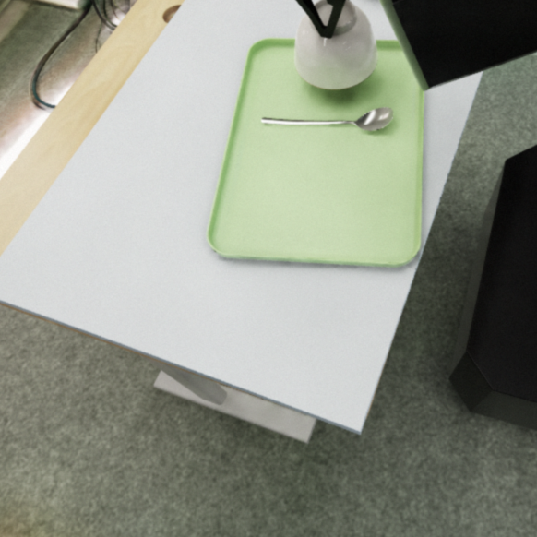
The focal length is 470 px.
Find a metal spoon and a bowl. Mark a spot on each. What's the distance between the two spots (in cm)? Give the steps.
Metal spoon: at (373, 123), depth ≈ 65.3 cm
Bowl: at (313, 54), depth ≈ 60.4 cm
Difference across the image ≈ 10.5 cm
Depth difference = 65.3 − 60.4 = 4.9 cm
Total distance = √(difference across the image² + depth difference²) = √(10.5² + 4.9²) = 11.6 cm
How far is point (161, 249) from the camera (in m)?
0.595
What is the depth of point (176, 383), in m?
1.148
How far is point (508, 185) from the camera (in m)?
1.066
